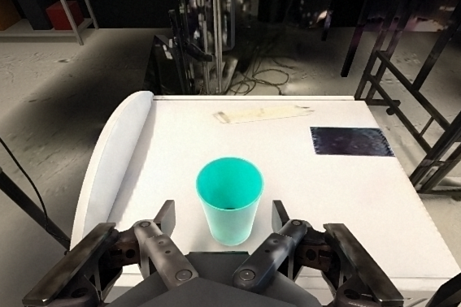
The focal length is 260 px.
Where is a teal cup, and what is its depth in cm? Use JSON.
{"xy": [237, 177], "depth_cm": 21.5}
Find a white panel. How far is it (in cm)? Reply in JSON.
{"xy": [101, 193], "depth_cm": 22.9}
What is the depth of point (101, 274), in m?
0.143
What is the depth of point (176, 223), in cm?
23.7
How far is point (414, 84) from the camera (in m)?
1.106
